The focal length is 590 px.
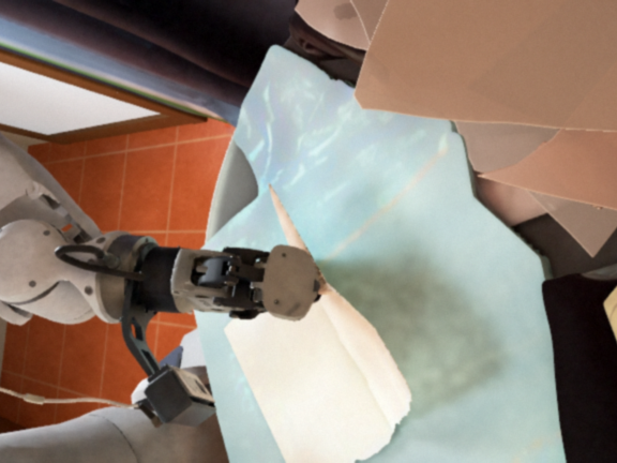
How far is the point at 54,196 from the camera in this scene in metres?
0.539

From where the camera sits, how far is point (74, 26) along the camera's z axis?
1049 mm

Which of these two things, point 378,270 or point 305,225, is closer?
point 378,270

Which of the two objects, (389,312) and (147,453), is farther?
(147,453)

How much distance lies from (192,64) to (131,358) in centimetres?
116.9

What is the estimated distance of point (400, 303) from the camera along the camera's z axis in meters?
0.576

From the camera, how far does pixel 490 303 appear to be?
51.6 cm

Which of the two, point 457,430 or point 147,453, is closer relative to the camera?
point 457,430

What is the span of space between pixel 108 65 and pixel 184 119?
52.8cm

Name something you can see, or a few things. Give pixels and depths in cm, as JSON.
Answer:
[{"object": "creased paper sheet", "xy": [337, 405], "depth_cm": 60.5}, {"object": "dark bag", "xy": [298, 28], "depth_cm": 67.5}]

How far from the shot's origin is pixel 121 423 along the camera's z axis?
74.6cm

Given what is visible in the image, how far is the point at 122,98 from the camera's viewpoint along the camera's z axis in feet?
5.605

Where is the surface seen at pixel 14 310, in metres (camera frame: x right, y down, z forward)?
(-0.257, 0.069, 0.524)

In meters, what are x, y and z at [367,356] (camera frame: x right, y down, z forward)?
(0.055, 0.114, 0.533)

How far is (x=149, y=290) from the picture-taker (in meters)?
0.494

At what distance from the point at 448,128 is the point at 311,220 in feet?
0.623

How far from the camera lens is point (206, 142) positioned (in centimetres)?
189.7

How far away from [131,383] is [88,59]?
44.35 inches
